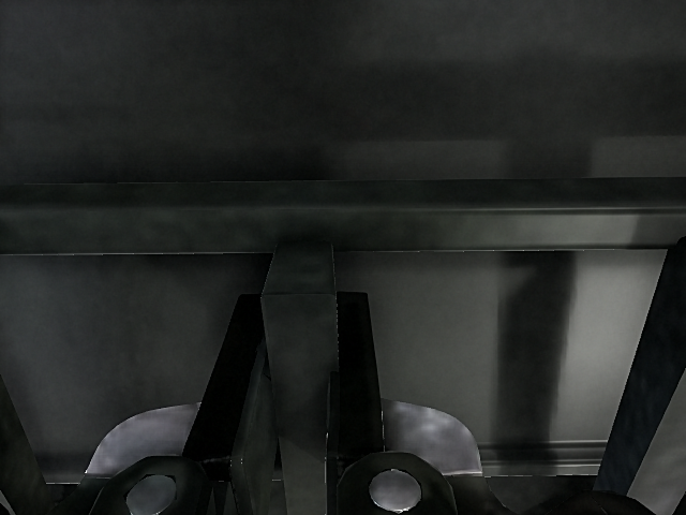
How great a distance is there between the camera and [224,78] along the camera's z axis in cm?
8.9

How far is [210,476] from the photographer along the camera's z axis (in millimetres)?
62

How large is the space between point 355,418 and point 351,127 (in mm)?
49

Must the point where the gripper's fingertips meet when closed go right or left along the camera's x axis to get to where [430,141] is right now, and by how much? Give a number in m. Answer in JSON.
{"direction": "right", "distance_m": 0.022}

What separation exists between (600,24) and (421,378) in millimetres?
74

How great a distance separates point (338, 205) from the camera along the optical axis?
0.075 meters

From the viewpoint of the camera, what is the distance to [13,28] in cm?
8.6

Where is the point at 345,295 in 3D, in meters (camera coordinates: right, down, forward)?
(0.000, 0.006, 0.092)

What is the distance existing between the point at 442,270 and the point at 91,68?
0.232 feet

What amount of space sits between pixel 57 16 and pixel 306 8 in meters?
0.039

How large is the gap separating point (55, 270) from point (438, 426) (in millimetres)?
79

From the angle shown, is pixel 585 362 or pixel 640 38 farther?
pixel 585 362

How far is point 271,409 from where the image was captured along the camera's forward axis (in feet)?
0.262

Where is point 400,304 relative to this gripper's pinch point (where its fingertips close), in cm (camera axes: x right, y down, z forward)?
(1.8, -0.6, 0.9)

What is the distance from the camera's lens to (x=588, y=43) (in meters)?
0.087

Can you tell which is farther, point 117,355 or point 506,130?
point 117,355

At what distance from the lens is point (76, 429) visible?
12.4 centimetres

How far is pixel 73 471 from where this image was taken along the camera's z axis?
0.414ft

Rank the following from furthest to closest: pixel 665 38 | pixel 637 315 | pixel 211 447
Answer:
1. pixel 637 315
2. pixel 665 38
3. pixel 211 447

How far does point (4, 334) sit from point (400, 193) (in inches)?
3.51

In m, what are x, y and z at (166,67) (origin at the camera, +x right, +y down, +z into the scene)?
(-0.029, -0.031, 0.089)

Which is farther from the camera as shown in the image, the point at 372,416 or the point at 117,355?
the point at 117,355

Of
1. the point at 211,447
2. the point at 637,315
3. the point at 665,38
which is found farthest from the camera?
the point at 637,315

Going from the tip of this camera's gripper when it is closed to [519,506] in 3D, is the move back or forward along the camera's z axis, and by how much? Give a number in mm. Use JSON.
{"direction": "forward", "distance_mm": 103}

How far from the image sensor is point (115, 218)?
0.248 feet

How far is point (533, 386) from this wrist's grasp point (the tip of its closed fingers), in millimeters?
53

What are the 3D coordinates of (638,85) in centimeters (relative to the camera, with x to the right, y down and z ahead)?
(4.9, -2.8, 8.9)
